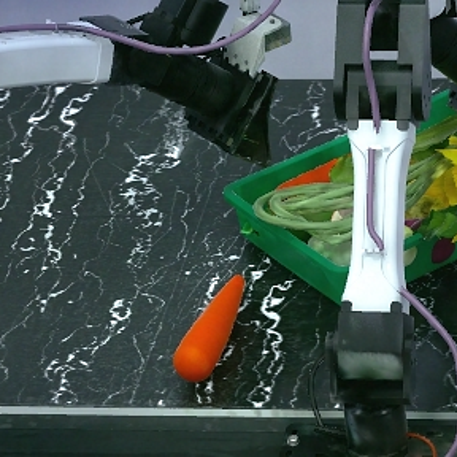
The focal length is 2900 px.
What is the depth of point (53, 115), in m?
3.625
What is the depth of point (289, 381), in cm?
309.2
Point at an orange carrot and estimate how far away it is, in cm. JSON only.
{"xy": [222, 310], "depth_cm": 314.0}
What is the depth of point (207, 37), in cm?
316.7
